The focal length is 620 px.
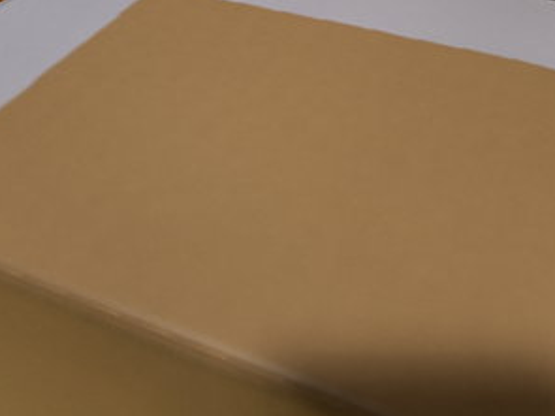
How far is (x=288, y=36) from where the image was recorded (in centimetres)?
14.2

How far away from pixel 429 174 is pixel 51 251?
6.3 centimetres

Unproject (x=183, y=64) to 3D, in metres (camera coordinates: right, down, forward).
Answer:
(-0.020, -0.030, 0.132)

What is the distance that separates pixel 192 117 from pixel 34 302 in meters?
0.045

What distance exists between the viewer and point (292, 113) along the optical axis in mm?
121

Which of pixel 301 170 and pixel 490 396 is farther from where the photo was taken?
pixel 301 170

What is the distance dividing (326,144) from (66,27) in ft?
0.227

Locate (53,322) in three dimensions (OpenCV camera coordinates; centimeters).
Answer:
(-3.4, 1.7, 9.4)

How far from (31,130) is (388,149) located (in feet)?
0.213

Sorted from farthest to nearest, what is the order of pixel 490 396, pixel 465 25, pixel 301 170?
pixel 465 25 → pixel 301 170 → pixel 490 396

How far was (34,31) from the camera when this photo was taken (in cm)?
14.1

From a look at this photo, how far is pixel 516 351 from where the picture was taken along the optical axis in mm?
82

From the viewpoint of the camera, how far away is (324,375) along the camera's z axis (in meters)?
0.079

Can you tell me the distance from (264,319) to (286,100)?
53mm

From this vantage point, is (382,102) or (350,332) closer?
(350,332)

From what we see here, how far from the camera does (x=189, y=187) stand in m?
0.105

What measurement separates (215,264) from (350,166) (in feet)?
0.105

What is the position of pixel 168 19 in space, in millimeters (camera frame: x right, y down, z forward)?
(-25, -43, 146)

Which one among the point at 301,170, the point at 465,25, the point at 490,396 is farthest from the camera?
the point at 465,25

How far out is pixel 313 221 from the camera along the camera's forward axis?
0.326ft

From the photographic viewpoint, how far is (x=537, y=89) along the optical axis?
12.9cm

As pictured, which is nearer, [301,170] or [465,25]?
[301,170]

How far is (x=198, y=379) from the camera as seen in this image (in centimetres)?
8.6
